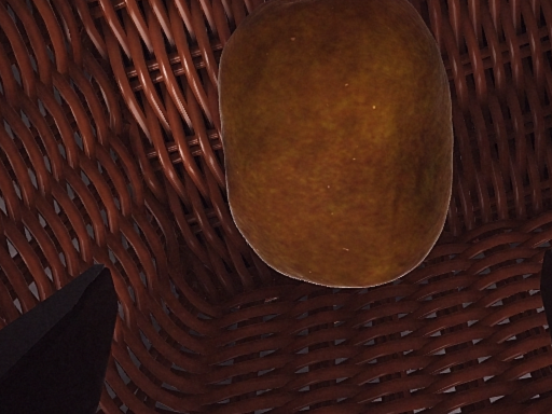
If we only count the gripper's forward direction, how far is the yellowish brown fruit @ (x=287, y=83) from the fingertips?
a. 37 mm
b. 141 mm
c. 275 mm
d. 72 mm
a

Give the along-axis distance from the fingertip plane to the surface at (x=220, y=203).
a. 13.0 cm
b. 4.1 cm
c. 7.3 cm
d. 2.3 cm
c

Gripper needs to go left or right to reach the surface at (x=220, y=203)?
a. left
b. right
a

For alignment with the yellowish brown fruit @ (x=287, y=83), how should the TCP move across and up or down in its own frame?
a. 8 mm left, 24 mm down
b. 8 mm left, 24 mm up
b

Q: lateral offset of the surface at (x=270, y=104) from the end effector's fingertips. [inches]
0.5 in left

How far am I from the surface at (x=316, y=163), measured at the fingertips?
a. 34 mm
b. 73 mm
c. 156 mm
a

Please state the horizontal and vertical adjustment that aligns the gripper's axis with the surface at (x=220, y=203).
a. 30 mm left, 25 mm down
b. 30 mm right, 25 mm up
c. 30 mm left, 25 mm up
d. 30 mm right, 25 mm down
a

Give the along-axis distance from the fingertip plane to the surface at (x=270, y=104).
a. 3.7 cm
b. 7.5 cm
a

